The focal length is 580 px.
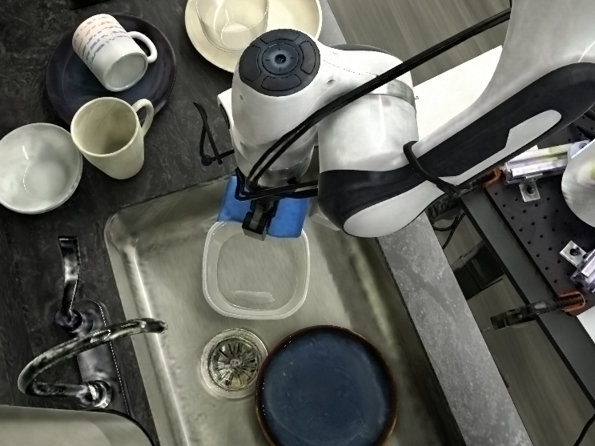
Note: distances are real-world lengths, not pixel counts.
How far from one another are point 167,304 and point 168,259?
0.259ft

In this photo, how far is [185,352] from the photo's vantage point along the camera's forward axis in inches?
37.43

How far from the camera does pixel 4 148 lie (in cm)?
86.2

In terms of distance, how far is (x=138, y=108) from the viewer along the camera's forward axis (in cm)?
82.6

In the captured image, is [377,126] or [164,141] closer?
[377,126]

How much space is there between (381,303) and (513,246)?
25.6cm

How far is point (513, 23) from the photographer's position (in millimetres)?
419

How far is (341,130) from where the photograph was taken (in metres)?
0.527

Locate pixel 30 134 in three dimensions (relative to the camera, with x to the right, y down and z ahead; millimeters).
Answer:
(-404, -133, 876)

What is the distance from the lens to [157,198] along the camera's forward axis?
902mm

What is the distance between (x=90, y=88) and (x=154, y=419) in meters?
0.527

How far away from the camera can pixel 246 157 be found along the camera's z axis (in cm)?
60.3

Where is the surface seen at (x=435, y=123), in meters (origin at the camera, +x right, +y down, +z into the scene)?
(0.251, -0.181, 1.068)

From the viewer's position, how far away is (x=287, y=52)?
501 mm

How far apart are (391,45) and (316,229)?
3.913 feet

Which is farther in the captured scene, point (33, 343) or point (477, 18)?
point (477, 18)

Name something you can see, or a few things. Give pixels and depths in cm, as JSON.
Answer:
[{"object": "white mug", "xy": [122, 67], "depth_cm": 89.7}, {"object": "cream mug", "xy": [102, 121], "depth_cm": 86.1}, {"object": "dark blue plate", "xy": [323, 371], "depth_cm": 93.6}, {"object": "white bowl", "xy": [47, 153], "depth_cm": 89.6}, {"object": "clear bowl", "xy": [231, 26], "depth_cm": 98.6}, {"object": "clear plastic container", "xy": [217, 303], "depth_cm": 94.5}]

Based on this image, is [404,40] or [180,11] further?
[404,40]
